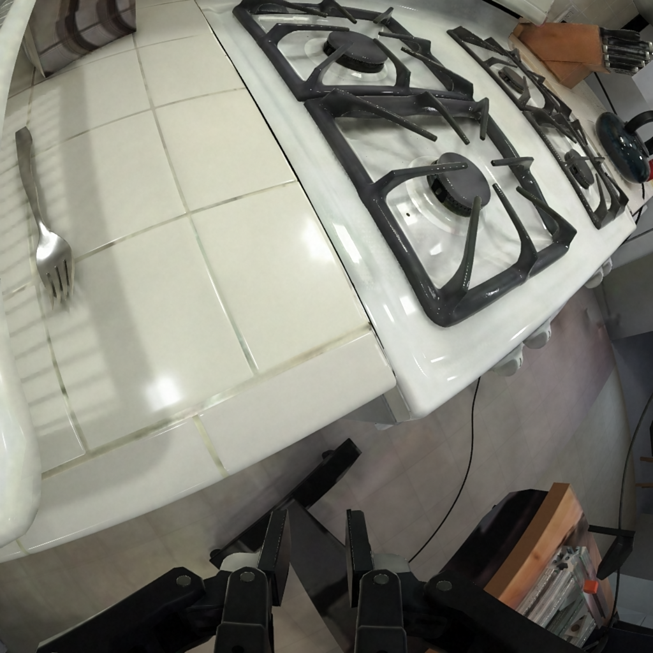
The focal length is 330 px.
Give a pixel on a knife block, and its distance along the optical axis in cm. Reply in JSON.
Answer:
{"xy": [549, 41], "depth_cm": 47.7}

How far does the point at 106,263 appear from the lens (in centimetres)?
16.4

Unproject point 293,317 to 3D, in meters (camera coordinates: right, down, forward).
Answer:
(-0.020, -0.005, 0.194)

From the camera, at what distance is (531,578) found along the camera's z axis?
9.95 inches

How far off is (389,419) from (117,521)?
20.3cm

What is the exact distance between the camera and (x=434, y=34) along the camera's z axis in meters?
0.390

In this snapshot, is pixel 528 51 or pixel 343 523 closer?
pixel 528 51

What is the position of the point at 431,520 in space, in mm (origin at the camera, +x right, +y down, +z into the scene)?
(439, 810, 1156)

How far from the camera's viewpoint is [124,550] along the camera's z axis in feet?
2.580

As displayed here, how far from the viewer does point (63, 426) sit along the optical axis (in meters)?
0.138

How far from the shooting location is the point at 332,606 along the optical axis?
40.6cm

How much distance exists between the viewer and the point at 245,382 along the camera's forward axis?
0.178m

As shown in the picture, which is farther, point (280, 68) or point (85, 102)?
point (280, 68)

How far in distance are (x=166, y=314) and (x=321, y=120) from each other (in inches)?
7.87

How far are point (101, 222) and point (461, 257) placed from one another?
0.296m

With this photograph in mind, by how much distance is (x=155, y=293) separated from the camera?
6.72 inches

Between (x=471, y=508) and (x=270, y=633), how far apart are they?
1.524 meters

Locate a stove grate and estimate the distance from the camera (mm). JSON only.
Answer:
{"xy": [455, 293], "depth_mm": 213}

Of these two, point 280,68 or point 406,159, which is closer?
point 280,68

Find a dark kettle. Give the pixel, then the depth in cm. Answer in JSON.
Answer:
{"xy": [612, 127], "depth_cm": 45.5}
